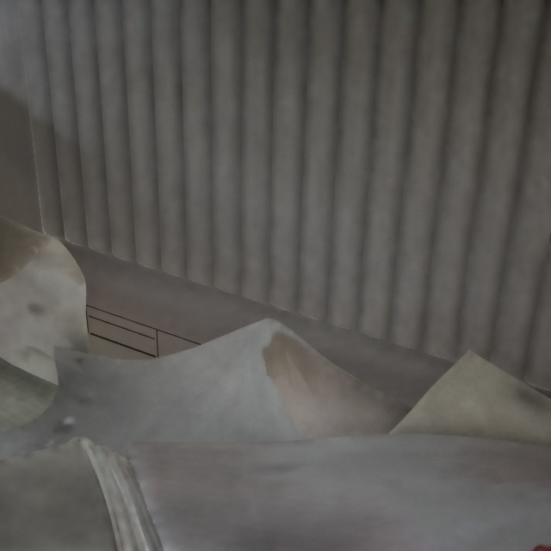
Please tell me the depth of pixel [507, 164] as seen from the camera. 28.2 cm from the camera.
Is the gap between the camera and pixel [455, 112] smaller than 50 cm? Yes.
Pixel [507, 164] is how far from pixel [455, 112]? Best guess: 2.1 cm.
